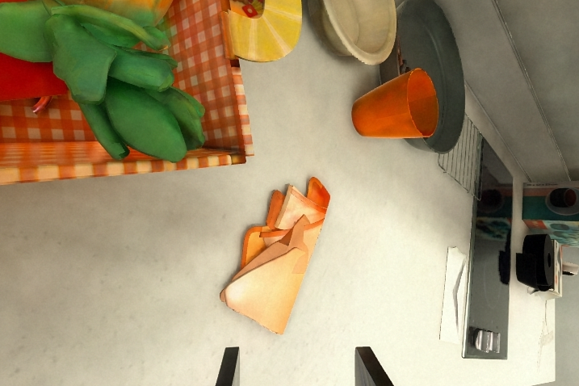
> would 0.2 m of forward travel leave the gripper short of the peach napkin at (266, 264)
no
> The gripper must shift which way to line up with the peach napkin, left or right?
left
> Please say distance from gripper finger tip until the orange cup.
about 0.277 m
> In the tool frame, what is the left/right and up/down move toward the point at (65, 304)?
0.140 m left, 0.008 m up
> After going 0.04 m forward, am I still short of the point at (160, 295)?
yes
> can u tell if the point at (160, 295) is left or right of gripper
left
